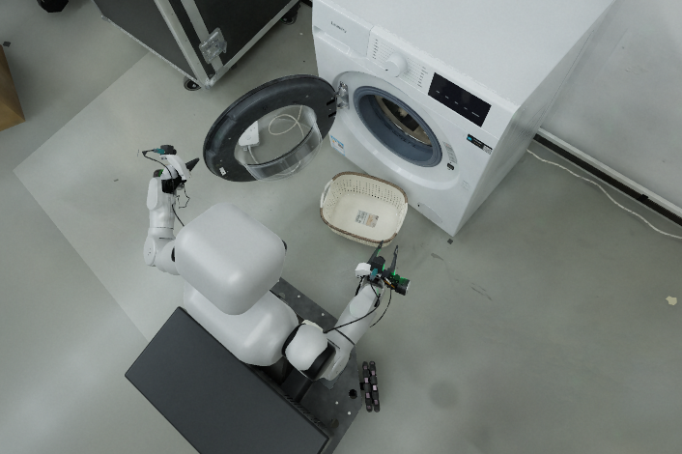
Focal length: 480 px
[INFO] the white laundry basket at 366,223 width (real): 1.0 feet
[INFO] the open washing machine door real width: 1.5 feet
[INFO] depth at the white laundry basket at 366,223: 6.1 feet
